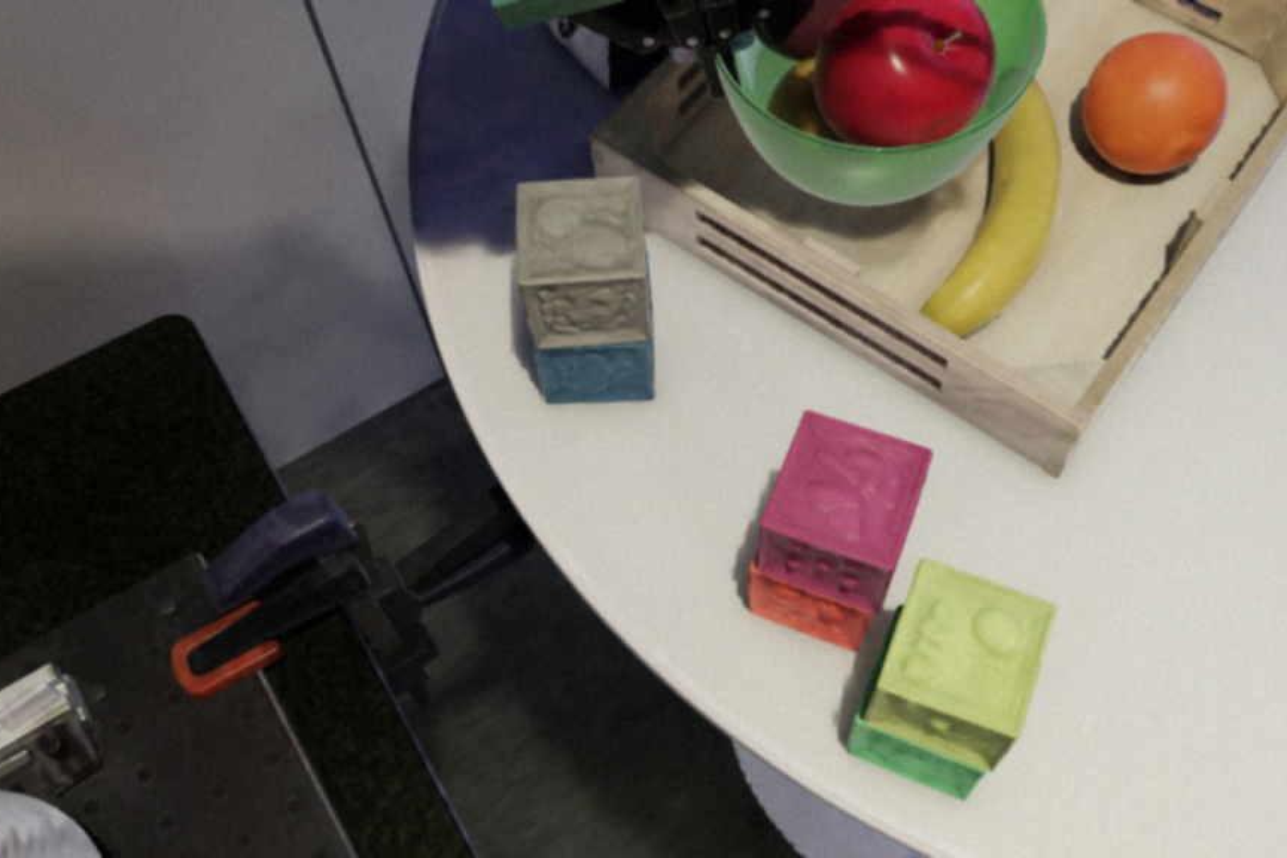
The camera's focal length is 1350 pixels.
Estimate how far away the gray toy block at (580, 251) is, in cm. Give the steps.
Real span ≈ 7.5 cm
Edge pixels: (575, 179), (587, 345)
Span in the image = √((587 − 575)² + (345 − 179)²) = 166 px
Depth = focal length × real span ÷ span in the image = 1350 × 7.5 ÷ 166 = 61.0 cm
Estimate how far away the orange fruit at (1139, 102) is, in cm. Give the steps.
Real span ≈ 7.1 cm
Edge pixels: (1082, 102), (1228, 102)
Span in the image = 1228 − 1082 = 146 px
Depth = focal length × real span ÷ span in the image = 1350 × 7.1 ÷ 146 = 65.7 cm
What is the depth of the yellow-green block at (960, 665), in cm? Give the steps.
Real span ≈ 5.3 cm
Edge pixels: (891, 641), (1033, 691)
Span in the image = √((1033 − 891)² + (691 − 641)²) = 151 px
Depth = focal length × real span ÷ span in the image = 1350 × 5.3 ÷ 151 = 47.4 cm
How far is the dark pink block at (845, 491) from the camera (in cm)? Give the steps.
Real span ≈ 7.3 cm
Edge pixels: (811, 591), (868, 429)
Span in the image = √((868 − 811)² + (591 − 429)²) = 172 px
Depth = focal length × real span ÷ span in the image = 1350 × 7.3 ÷ 172 = 57.3 cm
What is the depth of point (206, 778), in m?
0.60
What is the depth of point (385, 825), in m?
0.61
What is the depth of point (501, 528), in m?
0.73
